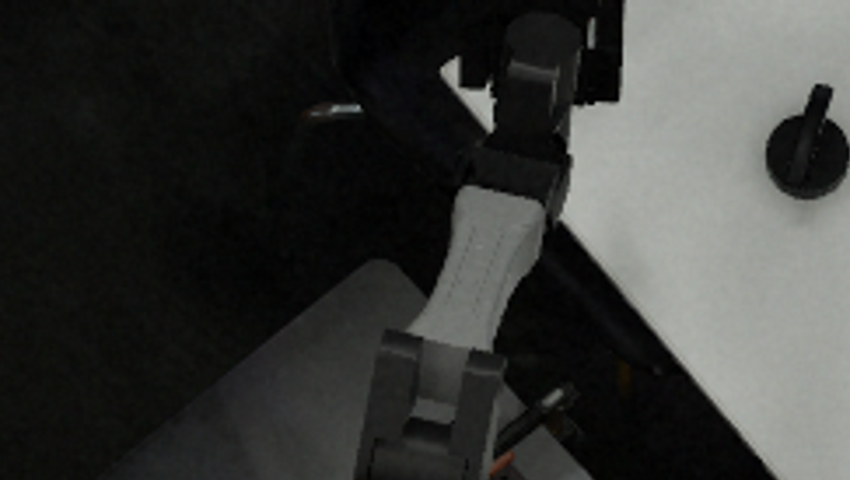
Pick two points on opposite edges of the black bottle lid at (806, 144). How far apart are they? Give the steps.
Real size ≈ 6.7 cm
Edge pixels: (766, 157), (844, 133)
Apparent size = sqrt((844 - 766)^2 + (157 - 133)^2) = 82 px
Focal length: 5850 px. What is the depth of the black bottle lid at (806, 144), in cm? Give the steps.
Distance from the camera = focal length * real size / apparent size = 5850 * 6.7 / 82 = 478.0 cm
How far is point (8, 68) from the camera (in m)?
5.634
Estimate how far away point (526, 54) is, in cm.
431.5
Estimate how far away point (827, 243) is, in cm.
477.2
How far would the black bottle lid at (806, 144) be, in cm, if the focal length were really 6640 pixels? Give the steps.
Distance from the camera = focal length * real size / apparent size = 6640 * 6.7 / 82 = 542.5 cm
